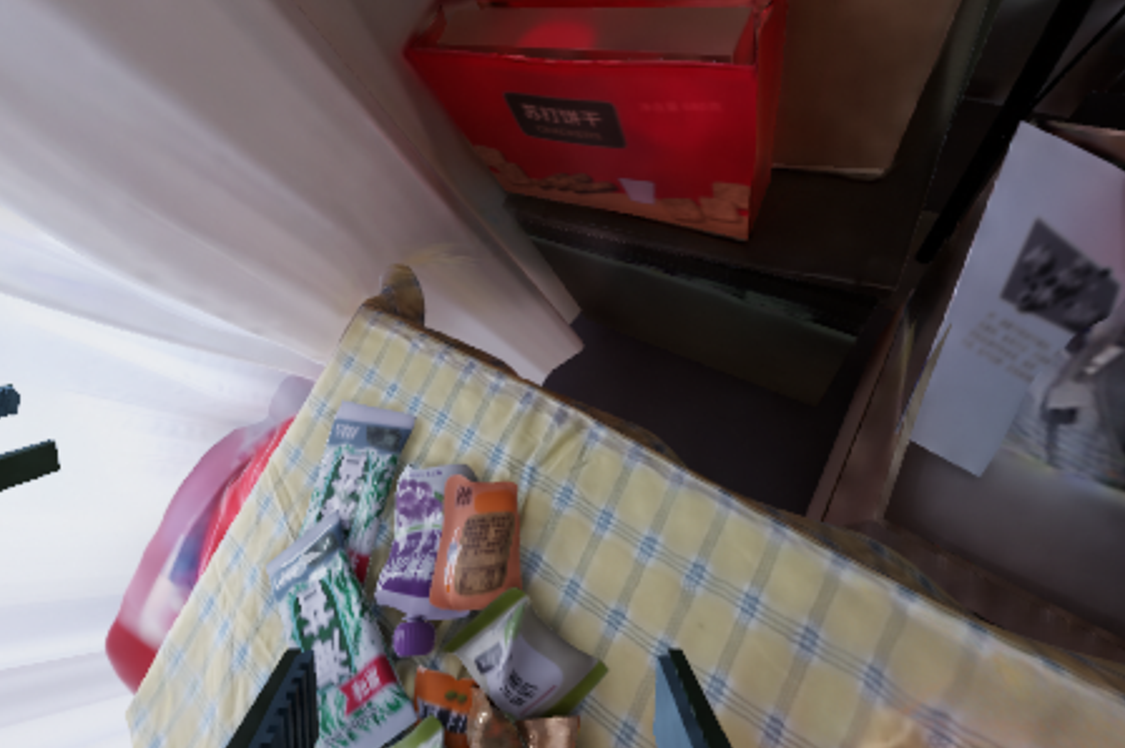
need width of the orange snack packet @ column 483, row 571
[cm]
5.4 cm
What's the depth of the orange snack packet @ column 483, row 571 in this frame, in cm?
32.3 cm
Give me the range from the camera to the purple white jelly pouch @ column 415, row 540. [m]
0.357 m
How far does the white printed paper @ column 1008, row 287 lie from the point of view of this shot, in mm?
395 mm
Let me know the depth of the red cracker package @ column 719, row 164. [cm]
44.3 cm
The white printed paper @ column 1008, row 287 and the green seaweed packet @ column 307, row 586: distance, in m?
0.587 m
